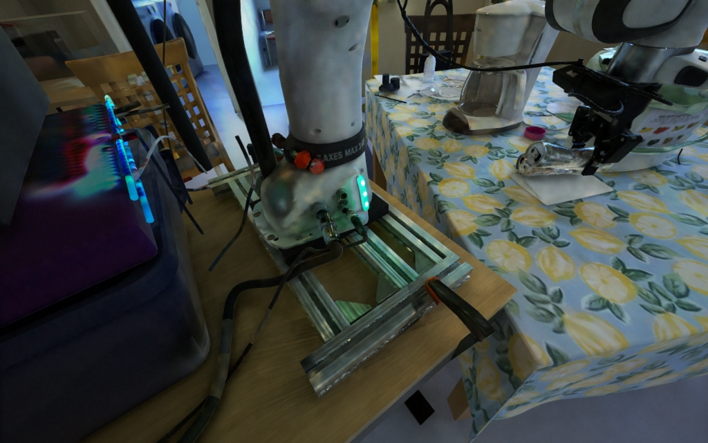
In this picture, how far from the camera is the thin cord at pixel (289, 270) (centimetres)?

37.1 cm

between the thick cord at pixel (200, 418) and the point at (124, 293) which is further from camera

the thick cord at pixel (200, 418)

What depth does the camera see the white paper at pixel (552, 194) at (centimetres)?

61.6 cm

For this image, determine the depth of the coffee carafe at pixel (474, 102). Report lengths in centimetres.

81.4 cm

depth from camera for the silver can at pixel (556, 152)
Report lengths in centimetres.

52.3 cm

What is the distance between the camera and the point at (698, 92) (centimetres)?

50.6 cm

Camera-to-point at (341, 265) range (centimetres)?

46.0 cm

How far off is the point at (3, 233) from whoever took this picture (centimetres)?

20.3 cm

